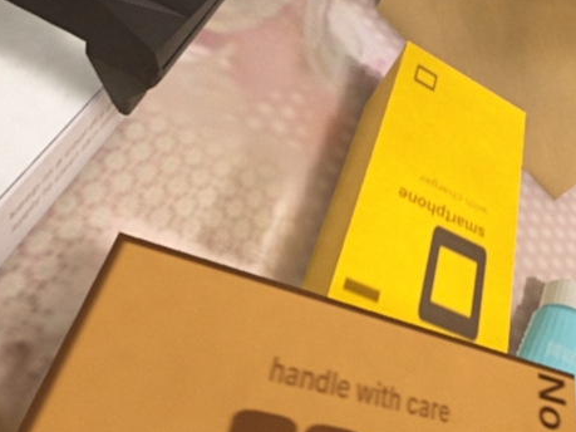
[request] Between the surface at <339, 330> and the small brown cardboard box near <168, 374>, what's the distance?
[reply] In the real scene, the surface at <339, 330> and the small brown cardboard box near <168, 374> are separated by 4.6 cm, point to point.
[request] What is the distance between the camera and the small brown cardboard box near <168, 374>?
[reply] The small brown cardboard box near <168, 374> is at a depth of 14.6 cm.
[request] Next: the surface at <408, 423> or the surface at <523, 25>, which is closer to the camera?
[reply] In this photo, of the surface at <408, 423> and the surface at <523, 25>, the one closer to the camera is the surface at <408, 423>.
[request] Distance of the surface at <48, 8> from the lens?
[reply] The z-distance from the camera to the surface at <48, 8> is 17.6 cm.
[request] So how far away from us is the surface at <410, 275> in this picture?
[reply] In this image, the depth of the surface at <410, 275> is roughly 22.4 cm.
[request] Could you estimate how far the surface at <339, 330> is from the camera?
[reply] In this image, the depth of the surface at <339, 330> is roughly 16.2 cm.
